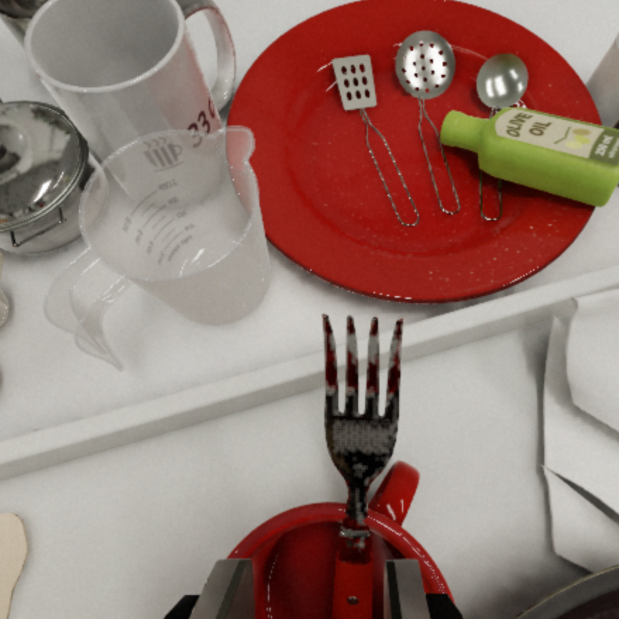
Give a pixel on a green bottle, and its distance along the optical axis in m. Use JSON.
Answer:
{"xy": [590, 164], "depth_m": 0.239}

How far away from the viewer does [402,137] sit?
31.6cm

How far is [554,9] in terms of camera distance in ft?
1.185

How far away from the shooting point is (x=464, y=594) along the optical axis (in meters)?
0.197

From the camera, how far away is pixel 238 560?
3.35 inches

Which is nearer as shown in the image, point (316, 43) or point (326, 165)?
point (326, 165)

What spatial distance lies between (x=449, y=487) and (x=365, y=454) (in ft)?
0.366

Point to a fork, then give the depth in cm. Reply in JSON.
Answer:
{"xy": [360, 434], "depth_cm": 13.5}

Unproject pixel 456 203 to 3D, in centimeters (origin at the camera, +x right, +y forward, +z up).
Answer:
(10.4, 29.1, 7.2)

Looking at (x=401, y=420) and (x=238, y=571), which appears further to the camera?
(x=401, y=420)

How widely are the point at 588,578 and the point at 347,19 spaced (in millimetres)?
388

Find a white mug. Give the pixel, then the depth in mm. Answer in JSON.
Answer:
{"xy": [106, 44], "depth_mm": 283}

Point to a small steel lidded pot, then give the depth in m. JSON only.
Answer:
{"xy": [20, 238], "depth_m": 0.287}

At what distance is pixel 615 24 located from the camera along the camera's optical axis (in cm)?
34.9

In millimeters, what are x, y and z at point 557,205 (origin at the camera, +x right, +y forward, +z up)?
(163, 267, 67)

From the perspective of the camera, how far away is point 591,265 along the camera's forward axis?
26.7 cm

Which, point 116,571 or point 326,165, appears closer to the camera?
point 116,571

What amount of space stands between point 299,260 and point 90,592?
0.691ft

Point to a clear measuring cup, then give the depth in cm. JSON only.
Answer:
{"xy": [169, 181], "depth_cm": 24.9}

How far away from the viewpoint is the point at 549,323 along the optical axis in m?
0.249

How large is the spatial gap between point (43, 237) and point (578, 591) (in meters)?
0.344

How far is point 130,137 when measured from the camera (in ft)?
0.826
